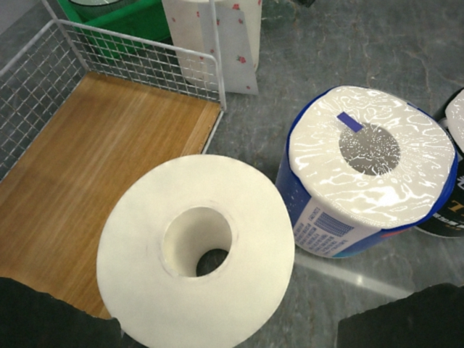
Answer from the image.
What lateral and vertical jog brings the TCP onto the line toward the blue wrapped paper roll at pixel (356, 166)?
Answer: 80 millimetres to the right, then 31 millimetres up
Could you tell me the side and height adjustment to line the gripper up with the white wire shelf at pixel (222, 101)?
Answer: 9 millimetres to the left, then 91 millimetres up
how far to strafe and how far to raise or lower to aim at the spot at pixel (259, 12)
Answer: 31 millimetres to the right, then 184 millimetres up
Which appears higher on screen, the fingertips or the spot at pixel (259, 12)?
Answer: the spot at pixel (259, 12)
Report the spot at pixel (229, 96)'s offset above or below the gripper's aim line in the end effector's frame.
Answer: 102 millimetres up
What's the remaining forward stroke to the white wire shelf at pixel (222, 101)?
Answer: 256 millimetres
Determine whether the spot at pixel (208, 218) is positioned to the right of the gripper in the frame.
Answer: nope
